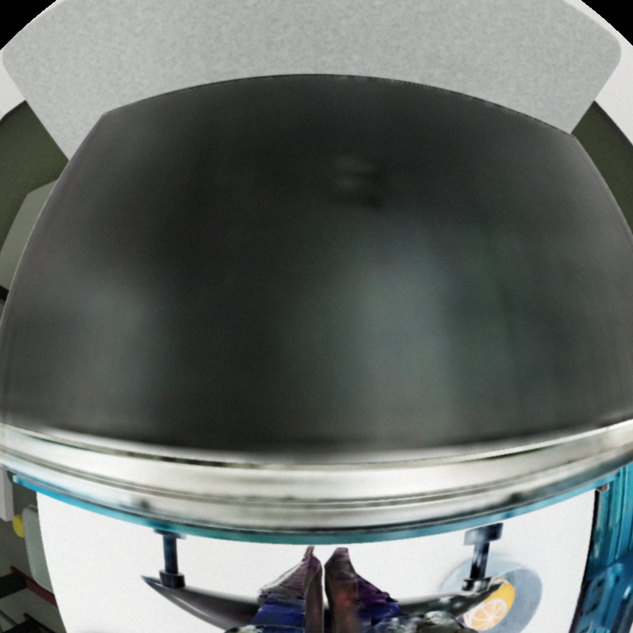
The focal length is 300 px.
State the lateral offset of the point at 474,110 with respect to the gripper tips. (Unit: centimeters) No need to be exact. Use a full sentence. The arm's lateral step to align the jaws with the point at 474,110 is 9 cm to the right.
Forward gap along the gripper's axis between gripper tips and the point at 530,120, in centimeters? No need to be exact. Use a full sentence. Counting only the direction the gripper points, the point at 530,120 is ahead of the jaw tips by 1 cm.
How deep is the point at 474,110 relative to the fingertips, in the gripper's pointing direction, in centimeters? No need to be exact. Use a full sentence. Moving straight along its axis, the tool tip reaches the level of the point at 474,110 after 1 cm.
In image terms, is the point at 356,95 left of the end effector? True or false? False
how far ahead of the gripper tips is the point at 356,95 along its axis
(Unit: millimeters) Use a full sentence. Ignoring sideways offset, the point at 356,95 is ahead of the fingertips along the gripper's pointing direction by 6 mm.
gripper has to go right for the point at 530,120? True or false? True
